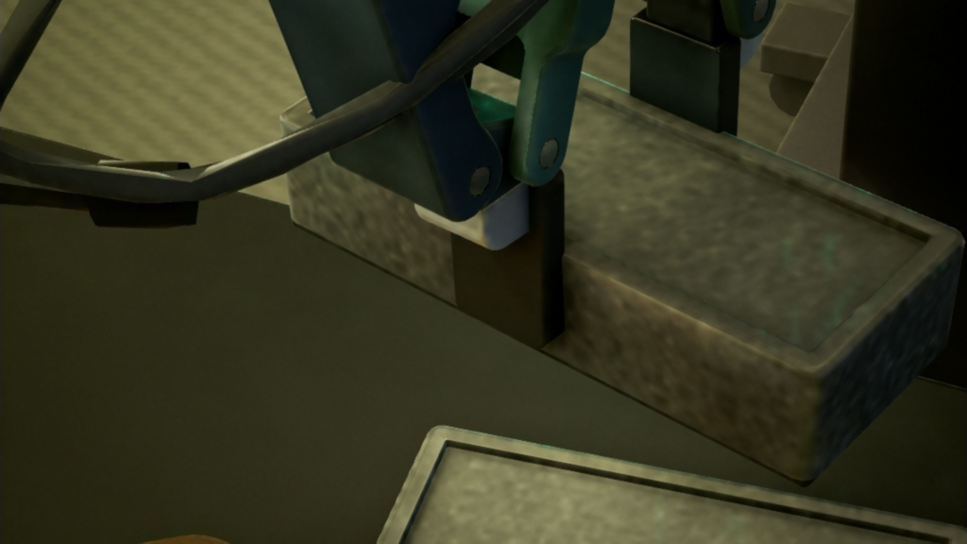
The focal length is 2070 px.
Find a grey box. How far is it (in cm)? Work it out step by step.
Location: (706, 230)
Opposite edges: (674, 421), (785, 156)
Size in the image = sqrt((785 - 674)^2 + (421 - 156)^2) = 287 px
True size ≈ 5.5 cm
Depth = focal length * true size / size in the image = 2070 * 5.5 / 287 = 39.7 cm
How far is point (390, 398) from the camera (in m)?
0.529
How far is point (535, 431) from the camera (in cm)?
51.8
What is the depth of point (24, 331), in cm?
55.4
